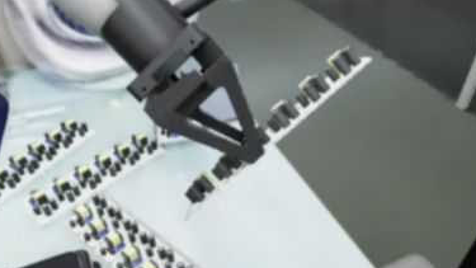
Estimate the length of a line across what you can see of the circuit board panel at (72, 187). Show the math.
Real size ≈ 18.8 cm
Edges: (28, 215), (152, 138)
Apparent size = √((152 − 28)² + (215 − 138)²) = 146 px
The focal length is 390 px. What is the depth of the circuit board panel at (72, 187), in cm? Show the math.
Depth = focal length × real size ÷ apparent size = 390 × 18.8 ÷ 146 = 50.2 cm
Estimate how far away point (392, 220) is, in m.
1.40
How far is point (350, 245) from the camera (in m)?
0.42
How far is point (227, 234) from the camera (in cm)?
43.7
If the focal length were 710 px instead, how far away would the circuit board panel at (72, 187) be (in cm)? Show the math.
Depth = focal length × real size ÷ apparent size = 710 × 18.8 ÷ 146 = 91.4 cm
